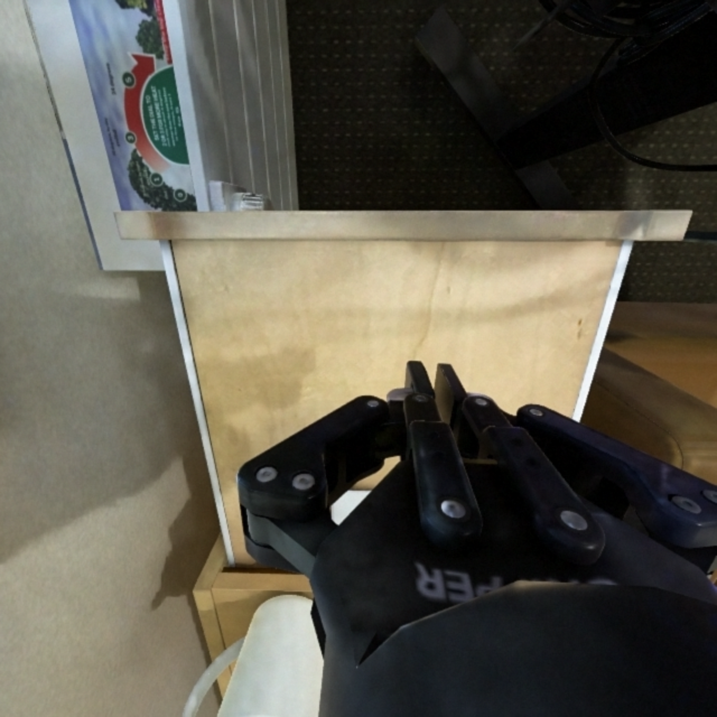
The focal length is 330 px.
For the log: distance between the spot at 276,606 and the spot at 277,29, in m? Leave out the unit.

0.798

From where the camera stands, is the spot at 104,499 or the spot at 556,285 closer?

spot at 556,285

How far does the spot at 223,702 lie from the point of view of this shot, in m? Leave out the unit.

0.269

Would you say the spot at 262,305 sits under 0.16 meters away from the camera? Answer yes or no.

no

